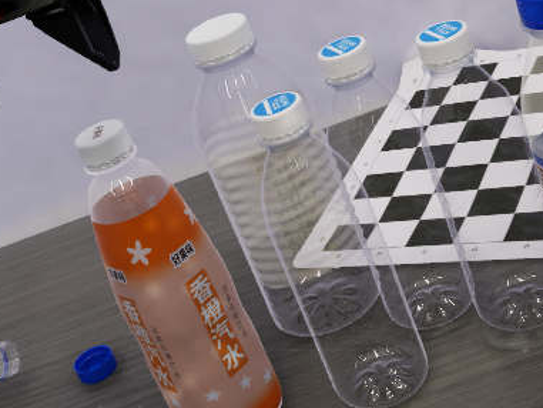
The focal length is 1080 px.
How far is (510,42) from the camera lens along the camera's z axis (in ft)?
3.473

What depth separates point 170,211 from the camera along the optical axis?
61.5 cm

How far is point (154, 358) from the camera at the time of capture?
657 millimetres

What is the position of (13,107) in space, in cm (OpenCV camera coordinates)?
(-25.1, -9.3, 103.6)

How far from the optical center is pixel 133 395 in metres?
0.771

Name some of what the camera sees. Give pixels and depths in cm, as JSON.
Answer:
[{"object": "orange soda bottle", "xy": [183, 273], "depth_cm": 62.2}]

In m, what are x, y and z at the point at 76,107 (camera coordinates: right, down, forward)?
(-0.190, -0.094, 1.043)

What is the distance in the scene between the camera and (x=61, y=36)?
1.678ft

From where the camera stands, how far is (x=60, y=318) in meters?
0.902

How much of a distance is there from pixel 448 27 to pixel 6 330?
19.41 inches

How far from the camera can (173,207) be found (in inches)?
24.32

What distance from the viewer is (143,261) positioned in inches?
24.12
